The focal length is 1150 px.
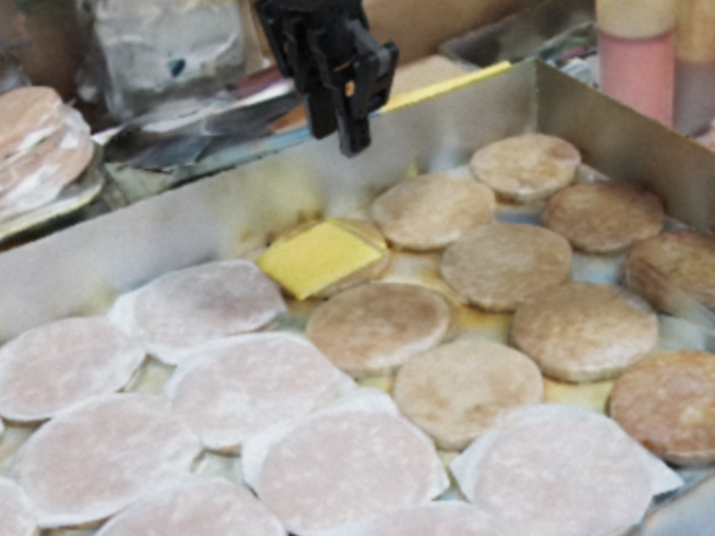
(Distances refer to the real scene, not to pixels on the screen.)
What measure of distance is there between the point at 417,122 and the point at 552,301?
0.748 feet

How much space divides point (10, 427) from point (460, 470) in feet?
1.010

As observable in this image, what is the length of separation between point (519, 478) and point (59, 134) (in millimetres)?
402

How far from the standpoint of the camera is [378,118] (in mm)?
945

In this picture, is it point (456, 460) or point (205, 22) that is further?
point (205, 22)

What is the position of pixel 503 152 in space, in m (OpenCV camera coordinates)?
(0.128, -0.101, 0.998)

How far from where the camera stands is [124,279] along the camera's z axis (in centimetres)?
89.6

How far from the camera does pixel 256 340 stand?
0.826 m

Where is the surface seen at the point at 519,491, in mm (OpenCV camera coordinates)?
(96, 132, 677)

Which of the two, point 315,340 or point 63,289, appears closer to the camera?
point 315,340

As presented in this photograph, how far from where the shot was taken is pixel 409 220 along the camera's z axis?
0.925 metres

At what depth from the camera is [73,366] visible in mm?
828

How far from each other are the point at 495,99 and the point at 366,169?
0.446 ft

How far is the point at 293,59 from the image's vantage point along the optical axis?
2.666ft

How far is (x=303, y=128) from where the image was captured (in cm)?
100.4

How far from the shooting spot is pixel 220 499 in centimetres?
70.4

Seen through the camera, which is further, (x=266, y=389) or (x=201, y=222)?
(x=201, y=222)

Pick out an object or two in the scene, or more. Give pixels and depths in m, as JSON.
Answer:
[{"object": "cooked patty", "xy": [692, 393], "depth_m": 0.720}, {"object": "paper-covered raw patty", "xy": [586, 468], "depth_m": 0.685}, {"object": "crumpled plastic bag", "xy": [169, 48], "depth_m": 1.064}, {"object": "yellow cheese slice", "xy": [327, 242], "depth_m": 0.913}]
